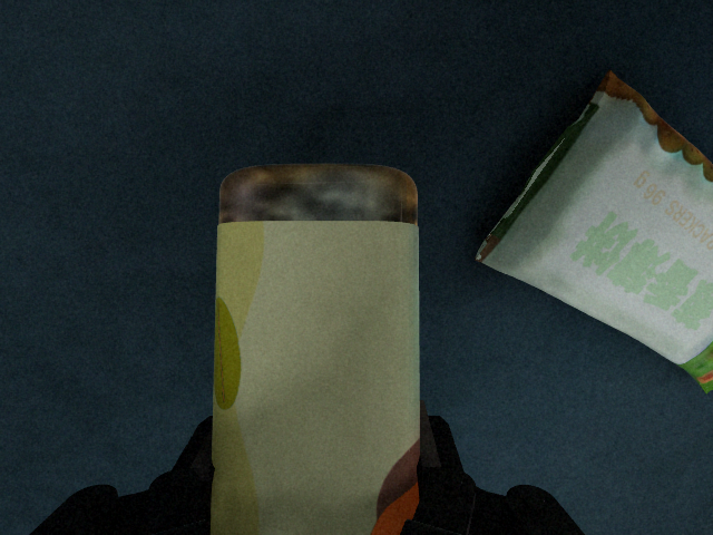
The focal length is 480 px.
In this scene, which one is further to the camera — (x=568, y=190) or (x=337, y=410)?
(x=568, y=190)

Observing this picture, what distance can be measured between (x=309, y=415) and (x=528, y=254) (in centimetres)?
13.1

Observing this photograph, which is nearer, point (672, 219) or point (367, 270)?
point (367, 270)

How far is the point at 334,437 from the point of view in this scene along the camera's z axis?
12.2cm

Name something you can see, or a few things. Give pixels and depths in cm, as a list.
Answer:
- drink bottle [308, 293]: 12.5 cm

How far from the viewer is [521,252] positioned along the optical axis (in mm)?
210

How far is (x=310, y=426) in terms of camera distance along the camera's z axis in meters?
0.12

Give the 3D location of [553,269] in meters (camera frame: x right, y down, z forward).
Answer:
(0.088, 0.001, 0.214)

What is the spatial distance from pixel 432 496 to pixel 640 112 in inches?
6.56

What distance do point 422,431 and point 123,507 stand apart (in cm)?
8.2

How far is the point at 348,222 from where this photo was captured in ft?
0.41

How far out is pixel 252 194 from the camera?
12.8cm

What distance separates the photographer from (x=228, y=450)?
124mm

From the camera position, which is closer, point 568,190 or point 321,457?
point 321,457

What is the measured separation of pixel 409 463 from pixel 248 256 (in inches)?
2.69

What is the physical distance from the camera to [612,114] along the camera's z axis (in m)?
0.19

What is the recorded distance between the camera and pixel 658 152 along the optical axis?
19.7 centimetres

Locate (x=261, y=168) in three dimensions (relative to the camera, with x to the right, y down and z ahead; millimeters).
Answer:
(-26, -27, 130)
